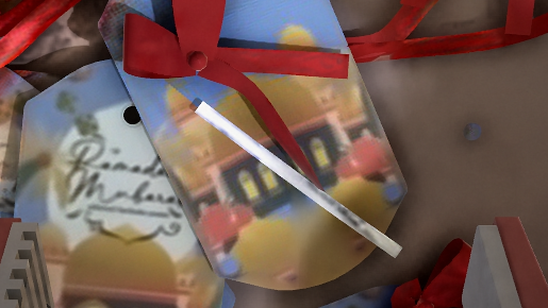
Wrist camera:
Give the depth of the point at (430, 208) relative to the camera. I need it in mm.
roughly 256 mm
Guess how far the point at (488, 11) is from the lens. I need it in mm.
roughly 244 mm
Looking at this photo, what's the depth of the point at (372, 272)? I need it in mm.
roughly 260 mm
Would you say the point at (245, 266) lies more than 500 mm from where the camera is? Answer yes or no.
no
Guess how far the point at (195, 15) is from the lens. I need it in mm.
roughly 227 mm
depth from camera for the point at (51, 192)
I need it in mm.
roughly 239 mm
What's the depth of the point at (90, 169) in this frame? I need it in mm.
roughly 240 mm
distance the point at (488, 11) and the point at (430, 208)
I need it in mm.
roughly 57 mm
